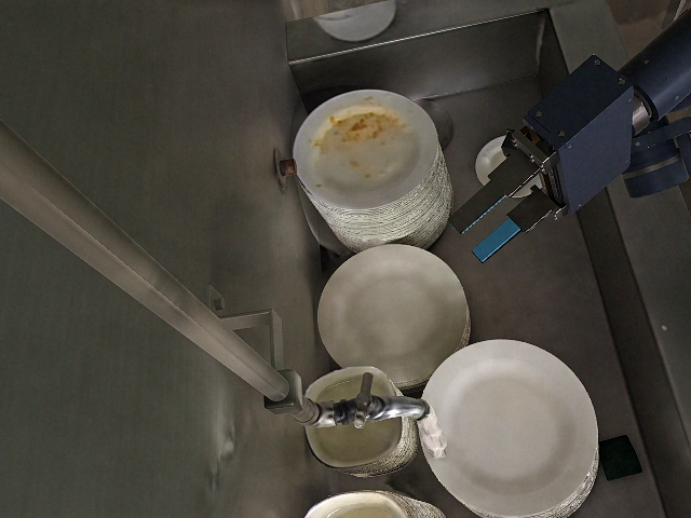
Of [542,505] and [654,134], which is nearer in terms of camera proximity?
[654,134]

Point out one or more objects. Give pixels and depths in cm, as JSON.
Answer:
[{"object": "dark green scouring sponge", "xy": [618, 448], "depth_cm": 98.0}, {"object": "white plate", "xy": [489, 427], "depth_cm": 90.9}, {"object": "metal tap handle", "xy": [361, 411], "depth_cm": 57.6}]

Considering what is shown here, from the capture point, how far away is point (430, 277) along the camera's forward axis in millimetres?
1067

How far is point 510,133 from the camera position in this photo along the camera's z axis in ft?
1.881

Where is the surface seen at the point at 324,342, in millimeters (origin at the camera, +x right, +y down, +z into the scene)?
(-35, 140, 1038)

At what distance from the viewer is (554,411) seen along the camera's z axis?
2.961 feet

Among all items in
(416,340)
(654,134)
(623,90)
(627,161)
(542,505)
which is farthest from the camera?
(416,340)

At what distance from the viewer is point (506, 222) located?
2.008 ft

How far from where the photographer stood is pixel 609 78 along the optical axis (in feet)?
1.577

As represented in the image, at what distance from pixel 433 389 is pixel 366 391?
1.218ft

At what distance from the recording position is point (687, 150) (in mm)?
780

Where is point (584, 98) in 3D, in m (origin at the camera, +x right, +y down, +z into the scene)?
(0.187, -0.125, 0.484)

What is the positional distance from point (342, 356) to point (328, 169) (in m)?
0.322

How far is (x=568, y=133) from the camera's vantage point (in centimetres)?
48.2

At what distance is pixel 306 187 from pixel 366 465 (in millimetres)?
462

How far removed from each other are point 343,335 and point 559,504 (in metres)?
0.414

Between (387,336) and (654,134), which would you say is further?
(387,336)

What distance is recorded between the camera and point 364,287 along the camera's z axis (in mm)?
1089
